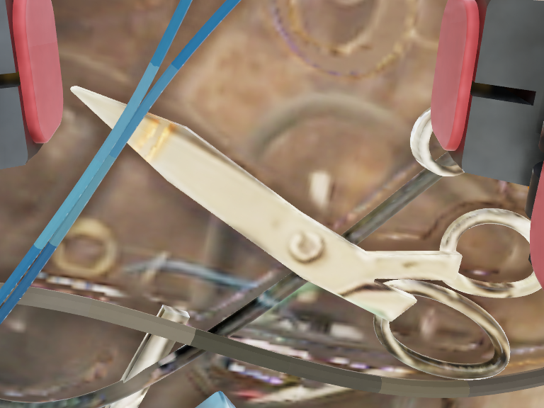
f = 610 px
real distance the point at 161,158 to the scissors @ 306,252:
6.2 centimetres
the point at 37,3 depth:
13.6 centimetres
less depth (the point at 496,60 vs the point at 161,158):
the point at 496,60
